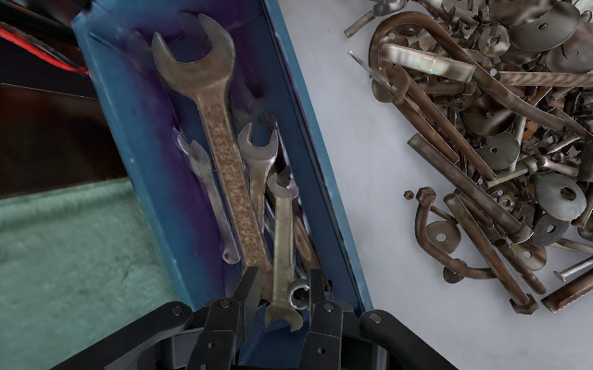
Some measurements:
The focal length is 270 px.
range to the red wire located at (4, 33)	130 mm
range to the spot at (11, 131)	136 mm
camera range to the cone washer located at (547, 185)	184 mm
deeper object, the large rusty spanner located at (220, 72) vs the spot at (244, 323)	The large rusty spanner located at (220, 72)
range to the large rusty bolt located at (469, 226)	193 mm
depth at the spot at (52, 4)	262 mm
